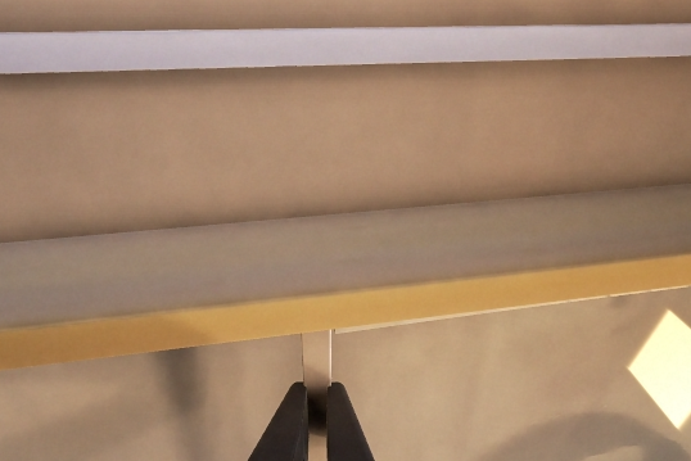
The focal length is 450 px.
**do i go right to grab the thin white strip seen at 162,49? Reply YES or NO.**
NO

**Point the gripper at the thin white strip seen at 162,49: going by the camera picture, up or down?**
Shift up, then it points at the thin white strip seen at 162,49.

